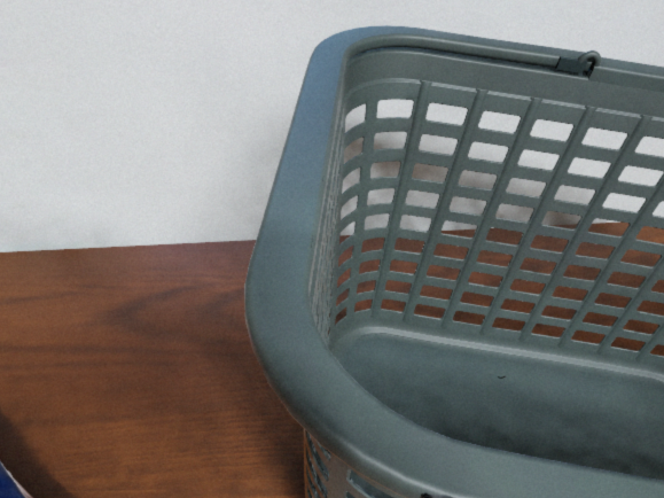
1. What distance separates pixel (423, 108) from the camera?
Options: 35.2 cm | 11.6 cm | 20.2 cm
35.2 cm
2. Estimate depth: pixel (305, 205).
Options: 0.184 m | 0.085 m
0.184 m
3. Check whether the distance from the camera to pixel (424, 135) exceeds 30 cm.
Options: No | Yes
Yes
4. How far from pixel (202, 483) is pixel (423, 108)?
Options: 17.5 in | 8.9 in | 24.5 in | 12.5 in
12.5 in
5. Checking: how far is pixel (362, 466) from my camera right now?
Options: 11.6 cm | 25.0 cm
11.6 cm
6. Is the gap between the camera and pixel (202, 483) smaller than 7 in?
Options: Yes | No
No
